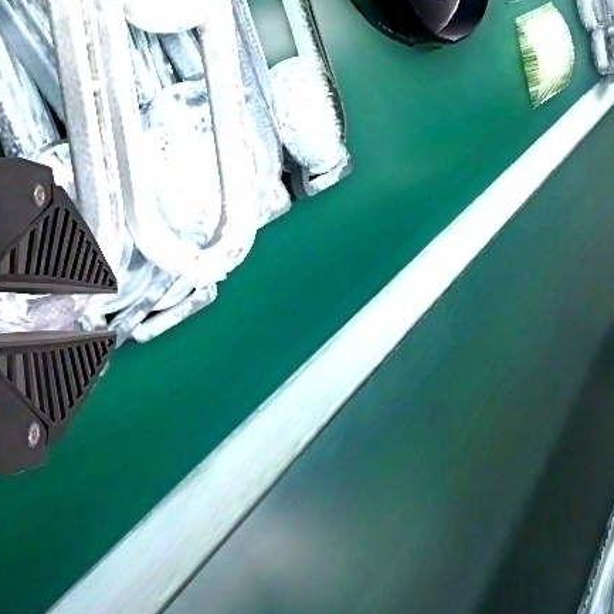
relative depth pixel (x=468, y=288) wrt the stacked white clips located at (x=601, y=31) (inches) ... -11
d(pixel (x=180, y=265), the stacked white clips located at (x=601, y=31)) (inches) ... 30
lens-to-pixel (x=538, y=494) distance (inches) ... 26
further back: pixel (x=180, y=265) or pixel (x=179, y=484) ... pixel (x=179, y=484)
